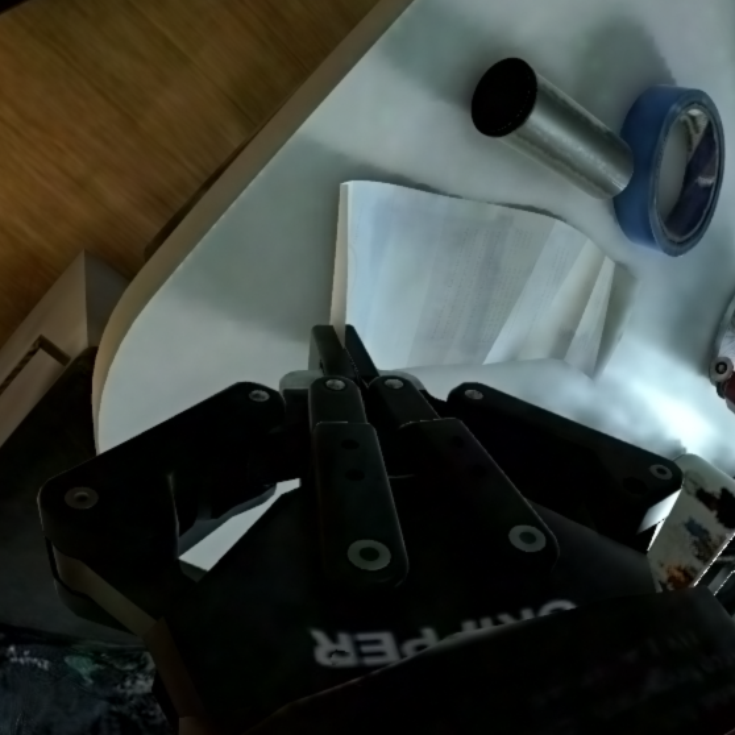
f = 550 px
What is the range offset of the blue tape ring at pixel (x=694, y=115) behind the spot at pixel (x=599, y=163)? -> 5.1 cm
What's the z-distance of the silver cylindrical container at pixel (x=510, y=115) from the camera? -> 18.7 cm
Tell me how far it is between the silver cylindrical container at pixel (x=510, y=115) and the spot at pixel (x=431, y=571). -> 16.8 cm
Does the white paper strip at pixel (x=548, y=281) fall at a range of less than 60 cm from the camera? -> Yes
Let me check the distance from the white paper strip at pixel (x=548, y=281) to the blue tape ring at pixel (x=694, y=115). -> 14.4 cm
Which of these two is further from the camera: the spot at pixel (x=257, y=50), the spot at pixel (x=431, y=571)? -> The spot at pixel (x=257, y=50)
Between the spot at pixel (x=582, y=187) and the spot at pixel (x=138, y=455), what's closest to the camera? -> The spot at pixel (x=138, y=455)
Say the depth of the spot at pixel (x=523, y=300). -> 26.6 cm
